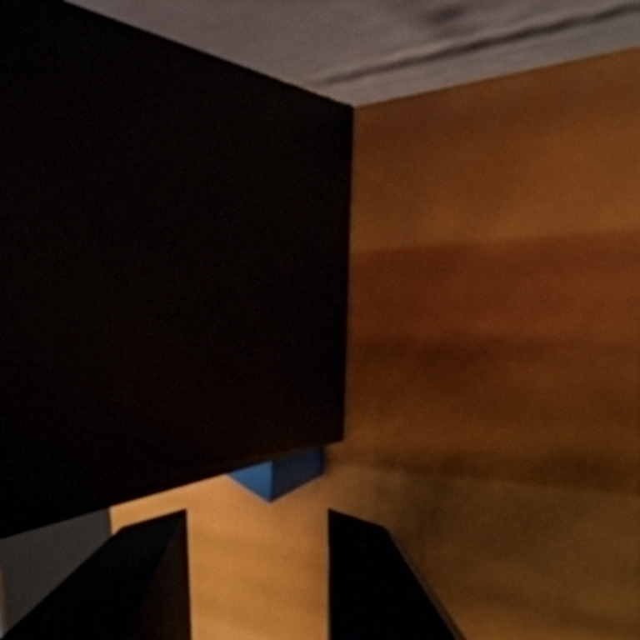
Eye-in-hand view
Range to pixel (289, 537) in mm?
Depth: 110 mm.
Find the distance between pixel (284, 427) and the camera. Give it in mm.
89 mm from the camera.
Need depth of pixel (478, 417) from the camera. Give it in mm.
92 mm or so.
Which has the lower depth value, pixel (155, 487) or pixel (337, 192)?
Pixel (155, 487) is nearer.
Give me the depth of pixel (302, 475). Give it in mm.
Looks like 100 mm.
